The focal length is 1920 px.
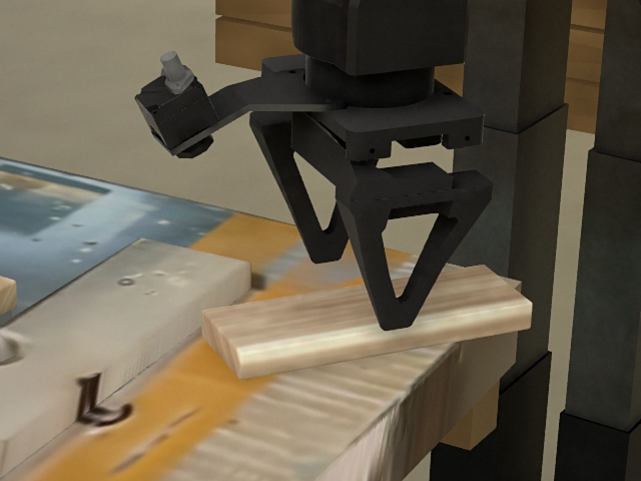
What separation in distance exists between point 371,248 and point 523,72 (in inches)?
16.62

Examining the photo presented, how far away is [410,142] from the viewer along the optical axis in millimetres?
855

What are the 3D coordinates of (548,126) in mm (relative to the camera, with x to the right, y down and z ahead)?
(150, -75, 1259)

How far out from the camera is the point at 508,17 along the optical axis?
1200 millimetres

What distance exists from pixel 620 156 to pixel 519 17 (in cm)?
10.7

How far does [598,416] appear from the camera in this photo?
1257 mm

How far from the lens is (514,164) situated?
4.033 ft

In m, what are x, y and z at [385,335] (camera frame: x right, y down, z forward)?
(0.029, 0.043, 0.868)

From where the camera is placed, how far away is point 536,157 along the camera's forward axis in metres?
1.25

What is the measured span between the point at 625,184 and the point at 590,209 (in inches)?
1.22

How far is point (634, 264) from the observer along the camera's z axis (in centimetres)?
120.6

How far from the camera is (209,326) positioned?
0.87 metres

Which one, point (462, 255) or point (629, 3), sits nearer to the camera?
point (629, 3)

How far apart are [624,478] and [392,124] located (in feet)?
1.73

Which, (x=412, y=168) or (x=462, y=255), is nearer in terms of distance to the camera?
(x=412, y=168)

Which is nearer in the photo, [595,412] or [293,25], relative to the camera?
[293,25]

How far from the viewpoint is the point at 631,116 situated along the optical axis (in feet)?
3.86

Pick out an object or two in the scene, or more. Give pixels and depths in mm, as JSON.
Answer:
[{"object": "light wooden plank", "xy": [463, 301], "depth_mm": 896}]
